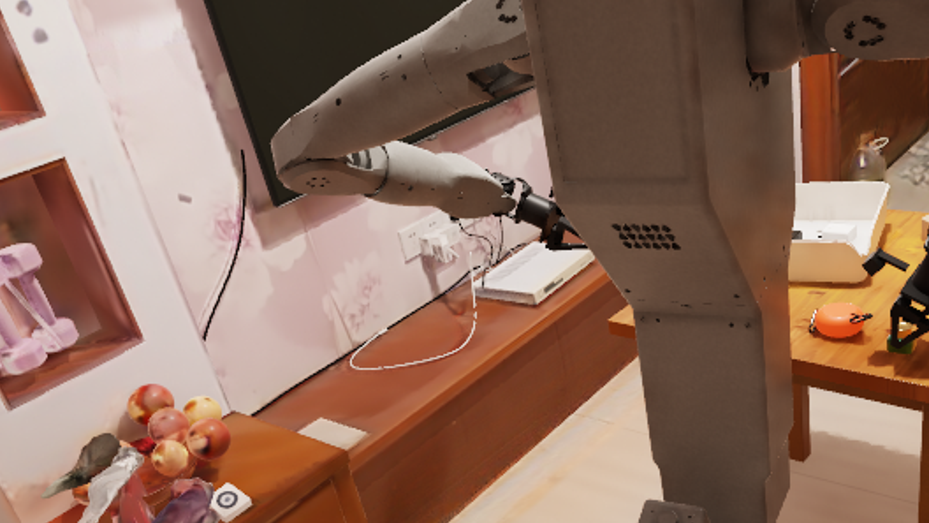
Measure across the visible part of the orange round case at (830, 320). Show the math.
Actual span: about 9.1 cm
Edge pixels: (811, 320), (863, 320)
Apparent span = 863 - 811 = 52 px
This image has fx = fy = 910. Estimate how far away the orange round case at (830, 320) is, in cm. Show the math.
Distance from the camera = focal length * actual span / apparent span = 910 * 9.1 / 52 = 159.2 cm
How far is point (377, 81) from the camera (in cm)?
124.3
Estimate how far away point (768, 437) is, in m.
1.289
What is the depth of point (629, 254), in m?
1.112
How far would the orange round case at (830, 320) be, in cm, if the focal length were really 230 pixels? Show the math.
Distance from the camera = focal length * actual span / apparent span = 230 * 9.1 / 52 = 40.2 cm
